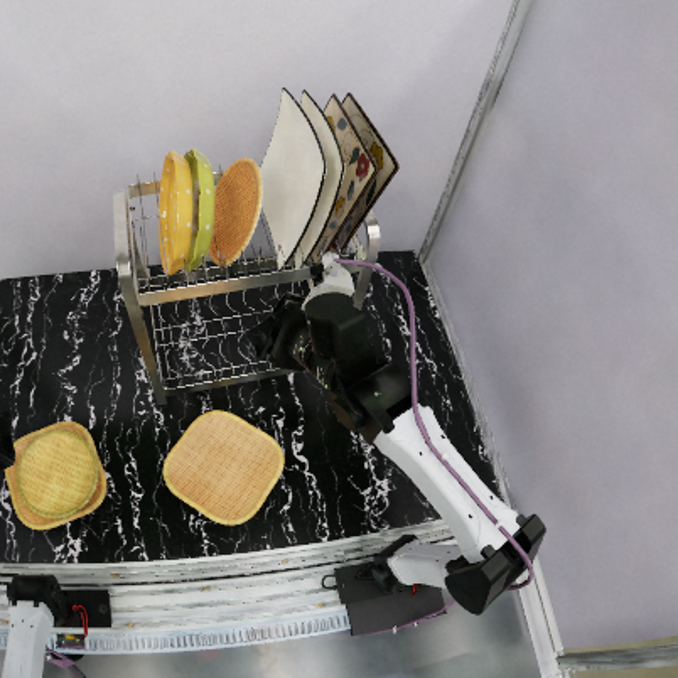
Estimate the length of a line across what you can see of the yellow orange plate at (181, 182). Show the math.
Physical size ≈ 18.2 cm
Edge pixels: (175, 151), (175, 272)
Apparent size = 272 − 151 = 121 px
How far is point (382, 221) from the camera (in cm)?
124.7
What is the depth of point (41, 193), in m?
0.952
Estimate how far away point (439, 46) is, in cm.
86.1
